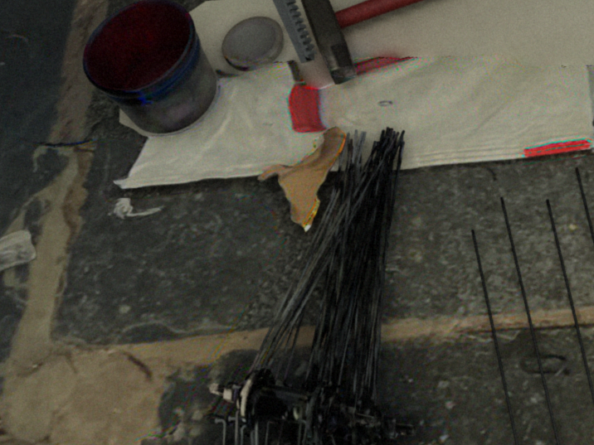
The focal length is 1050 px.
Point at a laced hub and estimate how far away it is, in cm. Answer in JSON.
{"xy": [301, 408], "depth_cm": 69.9}
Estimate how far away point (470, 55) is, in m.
0.914
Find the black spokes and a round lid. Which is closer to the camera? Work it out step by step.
Black spokes: at (357, 434), depth ≈ 72.2 cm
Round lid: at (255, 41), depth ≈ 97.4 cm
Compare the depths: 72.2 < 97.4
Closer to the camera: black spokes
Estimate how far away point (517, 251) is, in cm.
80.6
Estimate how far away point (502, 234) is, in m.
0.817
